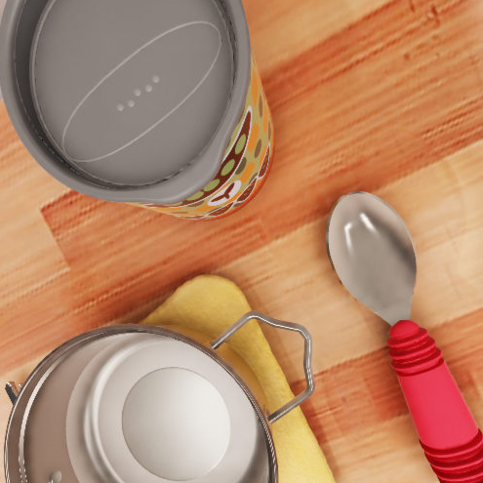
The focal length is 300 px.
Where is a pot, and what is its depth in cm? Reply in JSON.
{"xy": [114, 465], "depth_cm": 14.1}
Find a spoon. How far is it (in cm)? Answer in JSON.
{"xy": [367, 274], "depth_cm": 12.9}
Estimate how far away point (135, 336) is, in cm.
13.3
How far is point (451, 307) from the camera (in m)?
0.130
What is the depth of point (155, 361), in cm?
13.7
